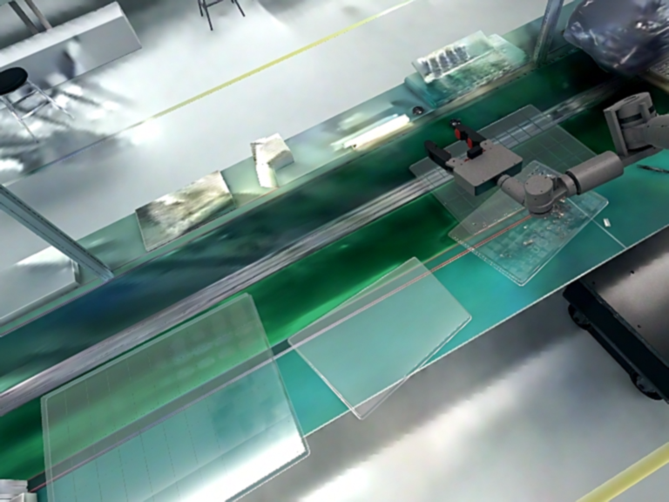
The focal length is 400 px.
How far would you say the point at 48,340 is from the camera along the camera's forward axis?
1.374m

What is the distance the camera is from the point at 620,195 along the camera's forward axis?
130.4 centimetres

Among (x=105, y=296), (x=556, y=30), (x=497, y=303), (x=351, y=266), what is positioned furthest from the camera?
(x=556, y=30)

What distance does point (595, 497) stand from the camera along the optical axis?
1468 millimetres

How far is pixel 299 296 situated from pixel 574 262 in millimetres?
859

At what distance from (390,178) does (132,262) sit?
1.017m

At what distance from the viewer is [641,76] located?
4.691ft

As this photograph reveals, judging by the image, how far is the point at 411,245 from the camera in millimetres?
1336

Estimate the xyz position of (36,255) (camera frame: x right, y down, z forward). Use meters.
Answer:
(-1.163, 0.019, 1.548)

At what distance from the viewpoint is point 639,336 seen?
1.366 m

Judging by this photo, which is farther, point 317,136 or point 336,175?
point 317,136

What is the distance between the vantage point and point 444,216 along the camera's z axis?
1374mm

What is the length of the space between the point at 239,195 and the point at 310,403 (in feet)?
2.813

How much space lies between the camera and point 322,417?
1.095 metres

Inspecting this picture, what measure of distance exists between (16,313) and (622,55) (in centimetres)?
235.6

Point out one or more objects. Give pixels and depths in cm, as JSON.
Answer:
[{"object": "clear parts tray", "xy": [510, 220], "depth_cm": 130.9}, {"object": "conveyor belt", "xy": [172, 275], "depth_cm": 143.1}, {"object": "conveyor rail", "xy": [165, 317], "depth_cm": 133.9}]

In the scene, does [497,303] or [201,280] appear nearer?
[497,303]

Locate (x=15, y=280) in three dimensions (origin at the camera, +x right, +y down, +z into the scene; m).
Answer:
(-1.205, 0.110, 1.499)
